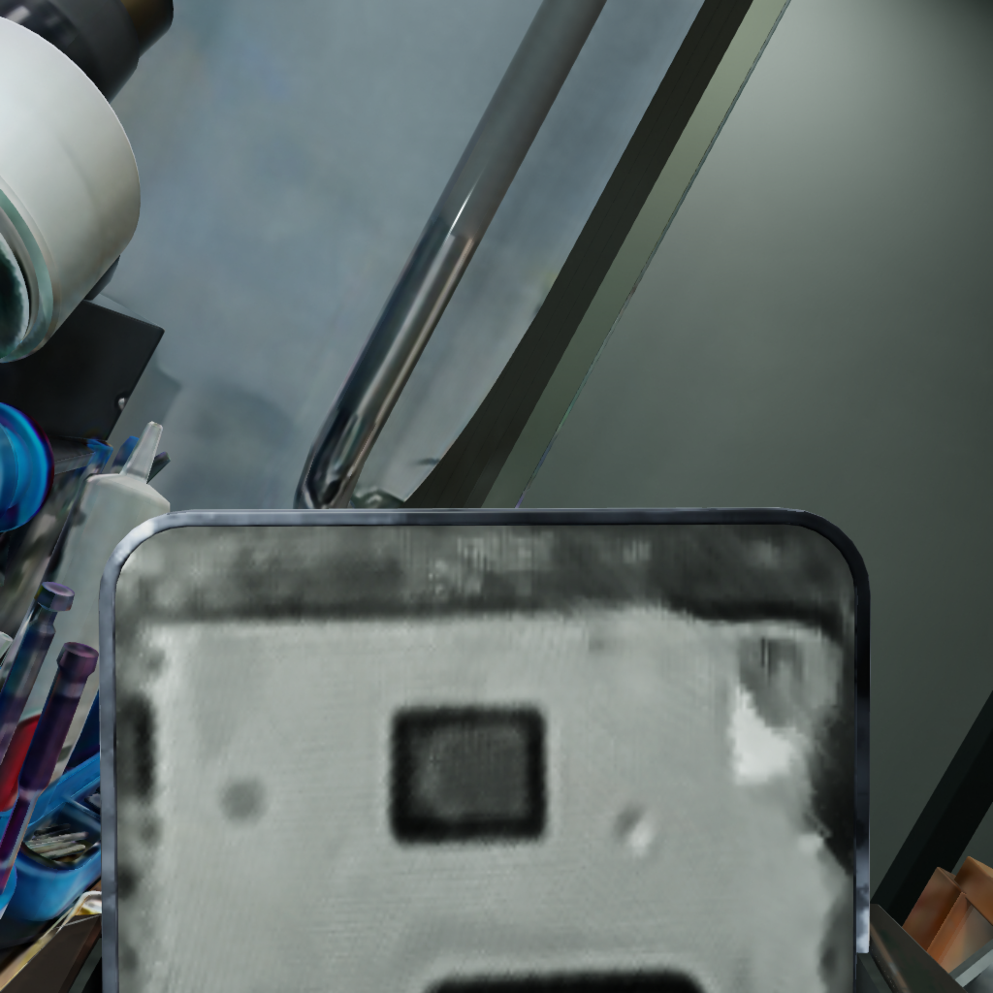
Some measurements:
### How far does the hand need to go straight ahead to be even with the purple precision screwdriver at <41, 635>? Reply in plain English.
The gripper's remaining advance to be level with the purple precision screwdriver at <41, 635> is 17.2 cm.

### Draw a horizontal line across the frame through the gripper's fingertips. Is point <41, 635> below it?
No.

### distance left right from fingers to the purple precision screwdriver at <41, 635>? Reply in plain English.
Compared with the fingertips, the purple precision screwdriver at <41, 635> sits off to the side by 14.2 cm to the left.

